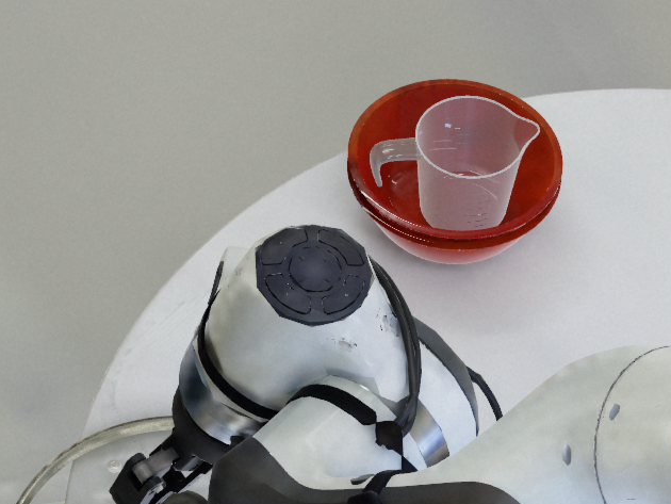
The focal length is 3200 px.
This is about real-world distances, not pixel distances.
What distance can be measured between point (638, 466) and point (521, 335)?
29.03 inches

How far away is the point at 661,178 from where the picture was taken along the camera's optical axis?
251.7 centimetres

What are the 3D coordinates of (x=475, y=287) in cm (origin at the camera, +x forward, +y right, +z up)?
(243.4, 10.6, -2.7)

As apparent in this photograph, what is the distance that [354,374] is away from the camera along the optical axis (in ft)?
6.225

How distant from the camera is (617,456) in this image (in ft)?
5.512

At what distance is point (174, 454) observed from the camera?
6.809 ft

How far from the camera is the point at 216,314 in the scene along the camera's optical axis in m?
1.932

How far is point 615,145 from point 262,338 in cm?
71.3

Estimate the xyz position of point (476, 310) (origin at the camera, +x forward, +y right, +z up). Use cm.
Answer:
(241.8, 10.6, -4.4)

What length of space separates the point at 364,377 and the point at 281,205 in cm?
60.4

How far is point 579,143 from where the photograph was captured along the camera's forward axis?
8.330 ft

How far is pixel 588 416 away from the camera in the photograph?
5.584ft

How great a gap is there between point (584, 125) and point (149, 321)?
1.314 feet

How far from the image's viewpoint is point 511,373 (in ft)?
7.802
